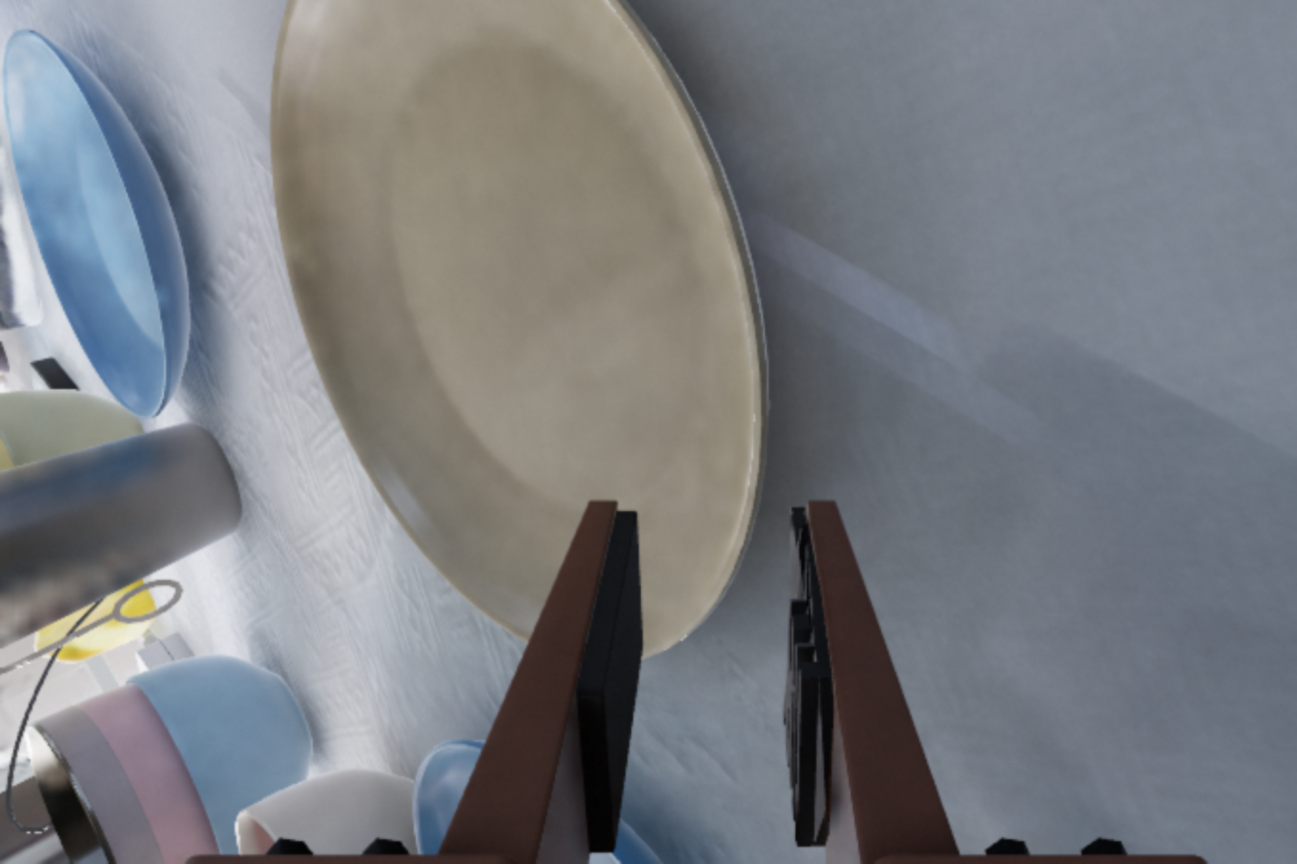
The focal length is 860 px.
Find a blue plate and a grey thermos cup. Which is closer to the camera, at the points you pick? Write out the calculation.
Blue plate: pixel (92, 237), depth ≈ 49.1 cm
Grey thermos cup: pixel (102, 491), depth ≈ 41.4 cm
Comparison: 41.4 < 49.1
Closer: grey thermos cup
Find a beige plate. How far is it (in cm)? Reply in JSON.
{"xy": [422, 157], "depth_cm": 24.8}
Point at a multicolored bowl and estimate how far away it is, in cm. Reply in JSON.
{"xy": [119, 784], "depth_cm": 41.1}
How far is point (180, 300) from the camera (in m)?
0.394
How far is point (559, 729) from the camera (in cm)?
8.8
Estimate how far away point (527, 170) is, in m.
0.218
